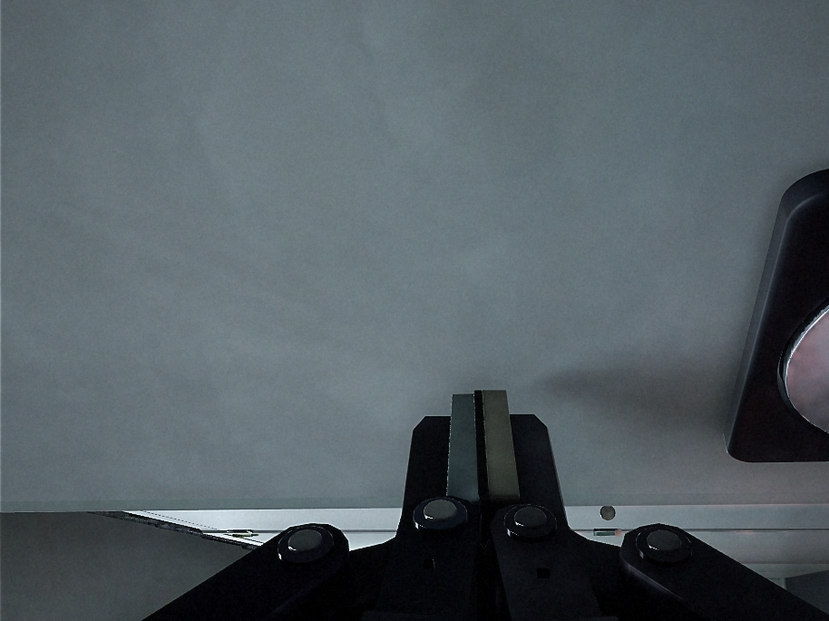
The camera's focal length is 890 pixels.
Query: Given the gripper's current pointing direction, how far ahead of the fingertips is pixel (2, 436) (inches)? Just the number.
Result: 1.0
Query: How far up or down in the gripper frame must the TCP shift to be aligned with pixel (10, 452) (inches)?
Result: down: 0.9
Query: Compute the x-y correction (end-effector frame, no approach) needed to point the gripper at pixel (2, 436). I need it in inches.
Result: left: 4.3, down: 0.6
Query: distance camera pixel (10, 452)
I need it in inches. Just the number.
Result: 8.3
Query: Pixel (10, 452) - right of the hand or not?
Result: No
